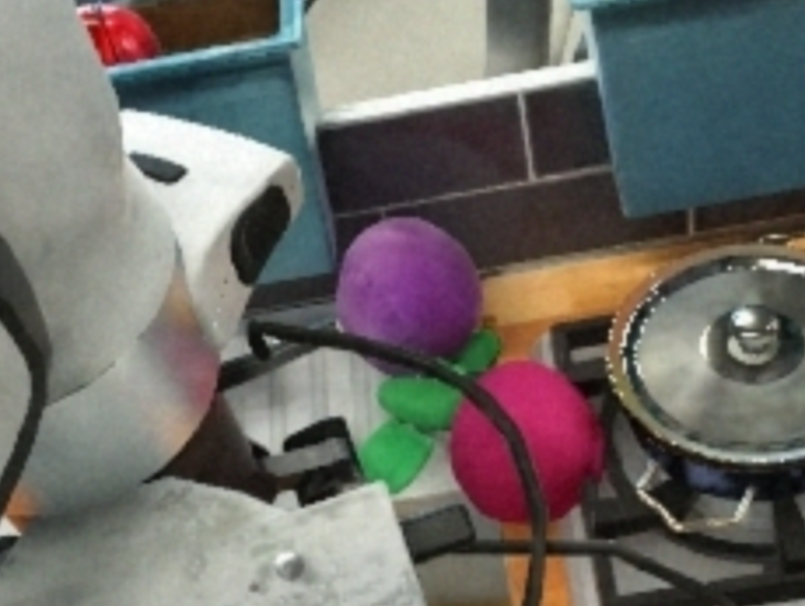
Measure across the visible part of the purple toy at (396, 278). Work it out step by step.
Real size ≈ 5.9 cm
Endpoints: (343, 263), (482, 304)
Apparent size = √((482 - 343)² + (304 - 263)²) = 145 px
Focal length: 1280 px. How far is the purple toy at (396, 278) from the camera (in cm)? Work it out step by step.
Depth = focal length · real size / apparent size = 1280 · 5.9 / 145 = 52.1 cm
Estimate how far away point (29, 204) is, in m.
0.260
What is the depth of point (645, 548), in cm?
46.4
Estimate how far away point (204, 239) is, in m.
0.341
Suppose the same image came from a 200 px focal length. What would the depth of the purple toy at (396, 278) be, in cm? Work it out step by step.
Depth = focal length · real size / apparent size = 200 · 5.9 / 145 = 8.1 cm
